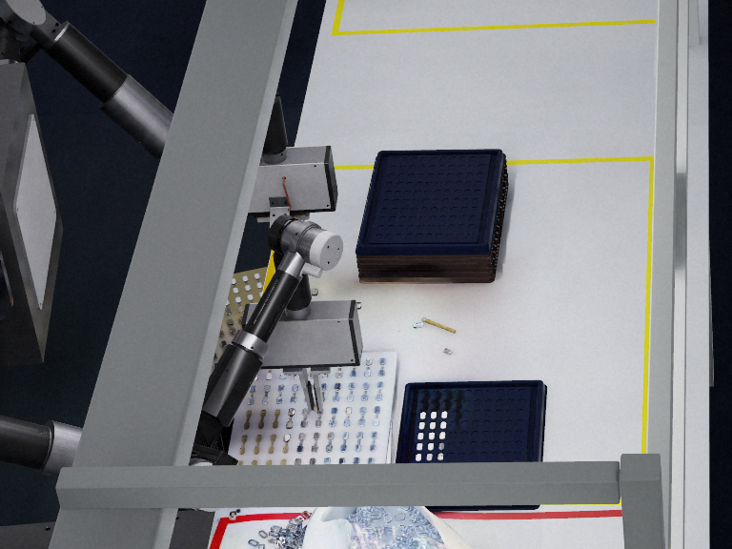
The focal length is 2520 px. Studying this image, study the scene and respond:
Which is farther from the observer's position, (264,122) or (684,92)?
(684,92)

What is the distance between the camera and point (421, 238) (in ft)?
12.410

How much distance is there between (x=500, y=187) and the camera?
3.878 m

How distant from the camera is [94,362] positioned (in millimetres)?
4940

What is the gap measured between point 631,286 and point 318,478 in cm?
173.9

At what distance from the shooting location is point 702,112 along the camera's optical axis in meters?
4.072

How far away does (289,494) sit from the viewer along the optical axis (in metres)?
2.066

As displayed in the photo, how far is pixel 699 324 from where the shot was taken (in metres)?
3.652

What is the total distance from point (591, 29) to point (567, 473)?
2.355 meters

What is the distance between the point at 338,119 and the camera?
13.693ft

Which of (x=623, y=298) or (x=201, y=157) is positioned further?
(x=623, y=298)

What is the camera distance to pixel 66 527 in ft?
6.849

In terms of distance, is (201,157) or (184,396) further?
(201,157)

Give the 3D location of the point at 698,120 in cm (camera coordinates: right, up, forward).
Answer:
(53.5, 24.8, 405.7)

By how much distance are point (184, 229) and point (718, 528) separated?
218.8 cm

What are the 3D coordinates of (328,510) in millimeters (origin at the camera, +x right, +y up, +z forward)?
(-49, -309, 3306)

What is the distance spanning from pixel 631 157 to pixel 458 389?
0.614 m
